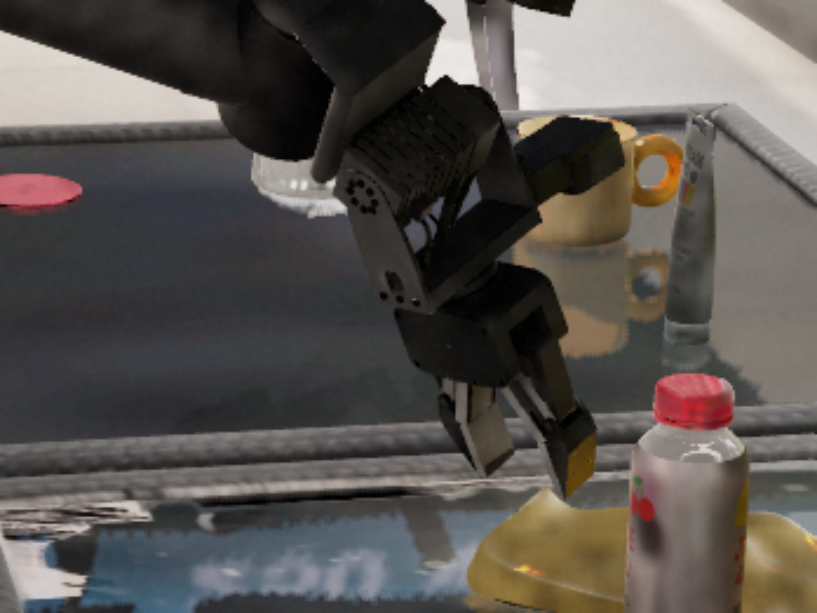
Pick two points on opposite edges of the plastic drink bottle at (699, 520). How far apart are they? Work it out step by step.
Physical size ≈ 6.1 cm
Endpoints: (629, 517), (746, 523)
Size in the image = √((746 - 629)² + (523 - 517)²) = 117 px
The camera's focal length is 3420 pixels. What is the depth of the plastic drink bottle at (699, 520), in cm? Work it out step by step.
Depth = focal length · physical size / size in the image = 3420 · 6.1 / 117 = 178.3 cm
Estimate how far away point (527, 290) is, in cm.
190.5
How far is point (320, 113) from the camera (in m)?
1.890
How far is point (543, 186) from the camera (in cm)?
193.0
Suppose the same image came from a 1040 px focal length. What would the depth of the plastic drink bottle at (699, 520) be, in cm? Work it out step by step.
Depth = focal length · physical size / size in the image = 1040 · 6.1 / 117 = 54.2 cm
